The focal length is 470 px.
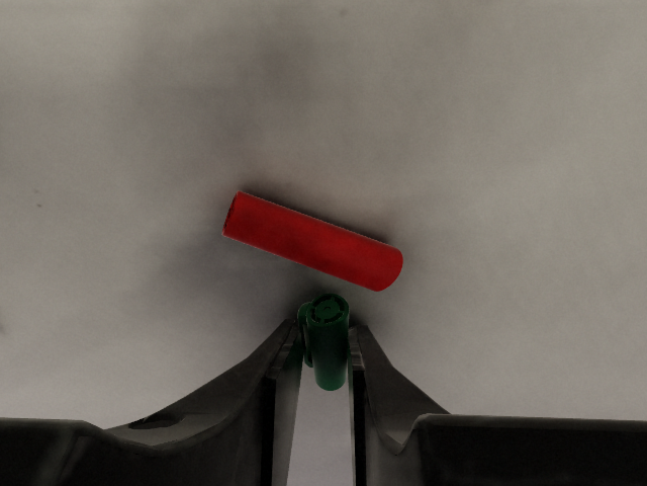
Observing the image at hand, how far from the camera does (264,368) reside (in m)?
0.104

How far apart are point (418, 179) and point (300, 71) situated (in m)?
0.035

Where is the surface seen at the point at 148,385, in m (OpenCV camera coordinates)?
(-0.071, 0.057, 0.188)

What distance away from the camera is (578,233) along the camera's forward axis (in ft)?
0.371

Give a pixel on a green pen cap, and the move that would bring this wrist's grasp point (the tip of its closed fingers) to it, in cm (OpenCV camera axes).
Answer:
(321, 325), offset (-0.1, -0.1, -1.7)

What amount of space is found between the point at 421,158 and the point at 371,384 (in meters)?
0.048

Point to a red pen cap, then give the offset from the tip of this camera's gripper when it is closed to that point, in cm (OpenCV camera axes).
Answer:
[245, 219], offset (-1.7, -2.8, -4.3)

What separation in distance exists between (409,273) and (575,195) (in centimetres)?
4.4

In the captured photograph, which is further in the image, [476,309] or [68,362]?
[68,362]

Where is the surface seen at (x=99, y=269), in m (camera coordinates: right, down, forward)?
(-0.064, 0.008, 0.133)

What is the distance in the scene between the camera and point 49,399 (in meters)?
0.204

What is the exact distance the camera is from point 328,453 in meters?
0.236

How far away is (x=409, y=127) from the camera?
9.4 centimetres

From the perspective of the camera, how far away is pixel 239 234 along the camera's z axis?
10.2cm

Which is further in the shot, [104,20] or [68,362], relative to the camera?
[68,362]

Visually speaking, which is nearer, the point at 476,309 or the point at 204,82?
the point at 204,82

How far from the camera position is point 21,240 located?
12.6 centimetres

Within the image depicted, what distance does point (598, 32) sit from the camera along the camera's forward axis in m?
0.078

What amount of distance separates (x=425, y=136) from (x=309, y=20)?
1.26 inches
